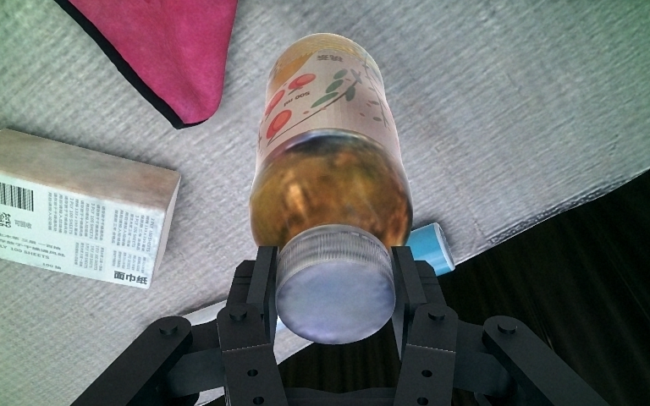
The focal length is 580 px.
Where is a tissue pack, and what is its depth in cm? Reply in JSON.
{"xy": [111, 196], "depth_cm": 41.7}
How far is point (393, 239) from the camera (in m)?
0.209
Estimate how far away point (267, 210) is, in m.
0.207
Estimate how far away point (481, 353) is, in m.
0.155
